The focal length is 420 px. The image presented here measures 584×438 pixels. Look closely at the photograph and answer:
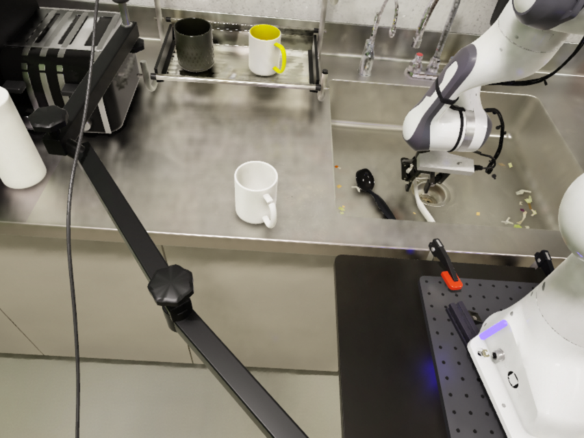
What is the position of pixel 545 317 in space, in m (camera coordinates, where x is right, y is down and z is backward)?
(0.333, 0.130, -0.555)

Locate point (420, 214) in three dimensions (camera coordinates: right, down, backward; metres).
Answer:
(0.351, -0.012, -1.151)

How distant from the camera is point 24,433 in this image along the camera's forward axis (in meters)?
1.348

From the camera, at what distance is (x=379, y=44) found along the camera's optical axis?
129.7 centimetres

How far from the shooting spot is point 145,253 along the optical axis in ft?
1.264

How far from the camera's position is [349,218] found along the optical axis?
89.6 centimetres

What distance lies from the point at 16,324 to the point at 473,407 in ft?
4.062

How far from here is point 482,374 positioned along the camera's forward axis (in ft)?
2.098

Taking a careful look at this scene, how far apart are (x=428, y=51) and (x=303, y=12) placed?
40.9 cm

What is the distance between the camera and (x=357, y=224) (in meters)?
0.888

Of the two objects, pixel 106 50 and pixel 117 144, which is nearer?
pixel 106 50

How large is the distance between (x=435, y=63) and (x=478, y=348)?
2.910ft

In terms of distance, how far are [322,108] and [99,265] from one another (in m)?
0.689

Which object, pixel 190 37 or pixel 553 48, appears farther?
pixel 190 37

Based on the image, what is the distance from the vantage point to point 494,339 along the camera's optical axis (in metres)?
0.643

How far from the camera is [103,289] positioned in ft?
3.498

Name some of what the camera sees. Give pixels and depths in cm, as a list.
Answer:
- dish drainer (226, 54): 118.8 cm
- dark cup (190, 37): 104.5 cm
- black kitchen utensil (364, 183): 119.5 cm
- white mug (257, 178): 87.2 cm
